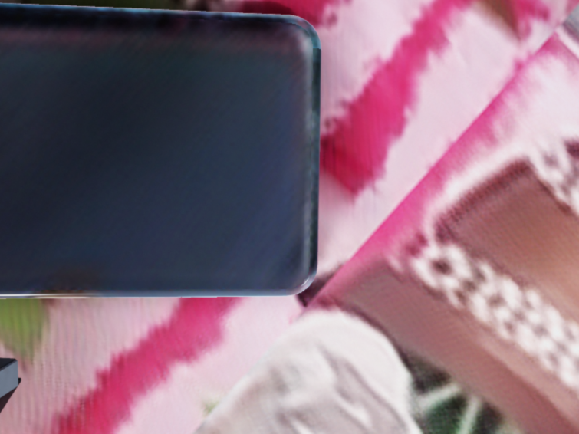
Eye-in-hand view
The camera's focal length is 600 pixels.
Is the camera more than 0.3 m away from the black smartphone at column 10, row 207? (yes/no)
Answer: No
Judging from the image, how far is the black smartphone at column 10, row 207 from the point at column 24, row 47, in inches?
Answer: Around 1.6 in
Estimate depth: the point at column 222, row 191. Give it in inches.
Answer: Around 6.5 in
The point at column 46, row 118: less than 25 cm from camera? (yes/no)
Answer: Yes
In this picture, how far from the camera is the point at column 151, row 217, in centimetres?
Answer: Around 16.4 cm
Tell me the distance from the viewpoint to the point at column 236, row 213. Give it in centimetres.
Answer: Around 16.5 cm
